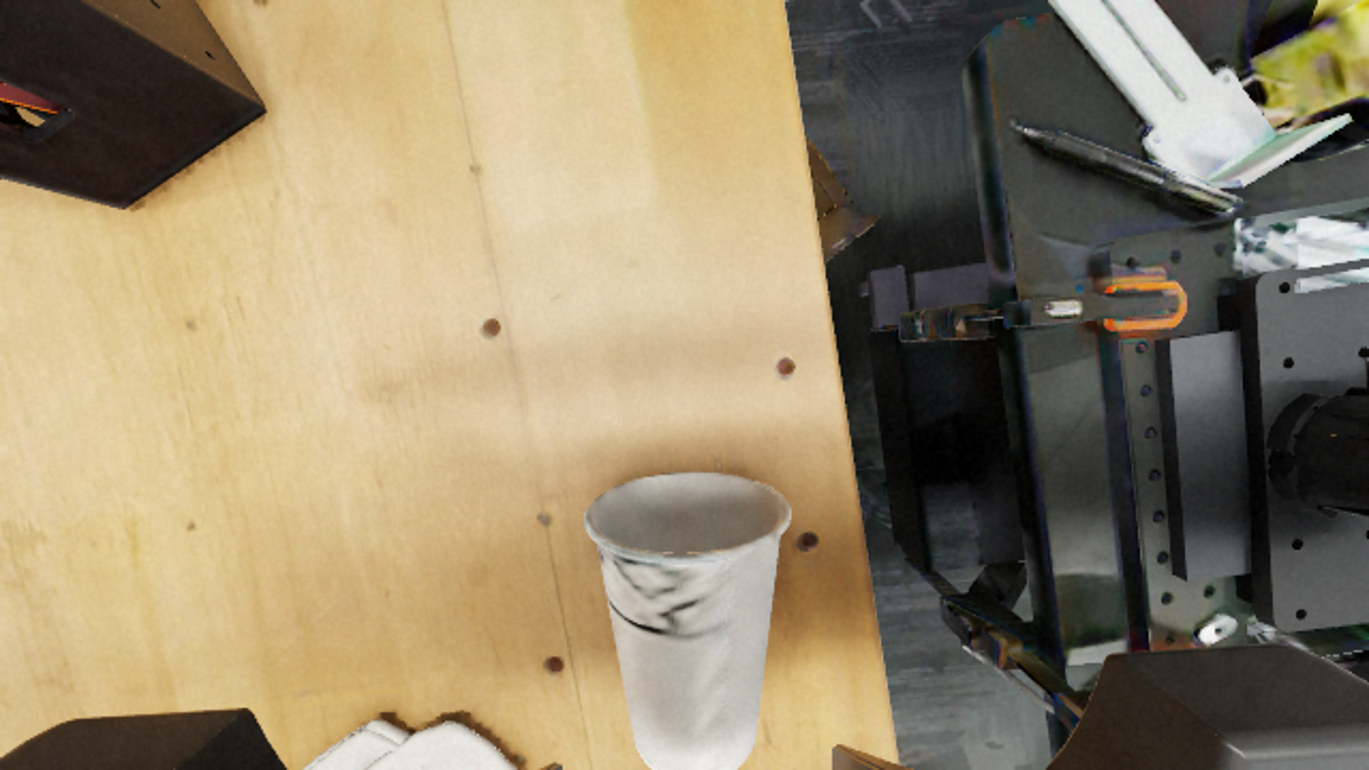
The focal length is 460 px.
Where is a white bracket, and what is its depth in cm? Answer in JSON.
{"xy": [1196, 103], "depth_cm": 26.6}
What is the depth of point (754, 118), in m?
0.20
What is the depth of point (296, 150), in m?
0.20
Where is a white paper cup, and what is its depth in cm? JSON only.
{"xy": [659, 544], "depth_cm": 20.7}
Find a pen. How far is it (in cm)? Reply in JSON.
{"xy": [1139, 172], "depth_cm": 26.4}
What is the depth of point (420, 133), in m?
0.20
